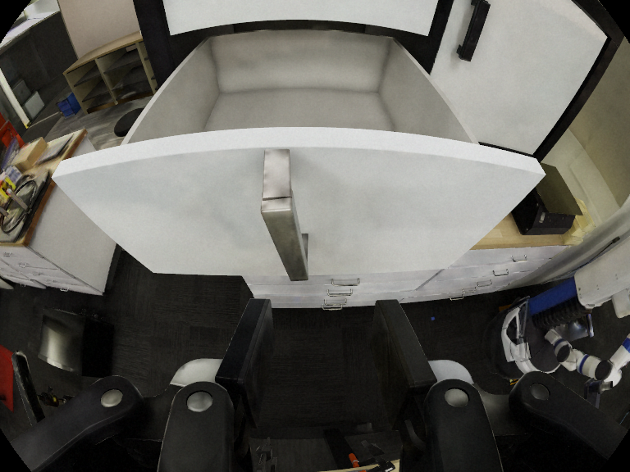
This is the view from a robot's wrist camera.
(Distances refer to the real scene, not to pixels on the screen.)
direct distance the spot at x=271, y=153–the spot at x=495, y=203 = 15.5cm
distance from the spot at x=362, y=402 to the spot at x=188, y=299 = 122.3cm
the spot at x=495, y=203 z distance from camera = 14.9cm
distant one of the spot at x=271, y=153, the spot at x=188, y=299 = the spot at x=188, y=299
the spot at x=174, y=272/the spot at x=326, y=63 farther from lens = the spot at x=326, y=63
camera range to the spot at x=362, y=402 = 120.2cm
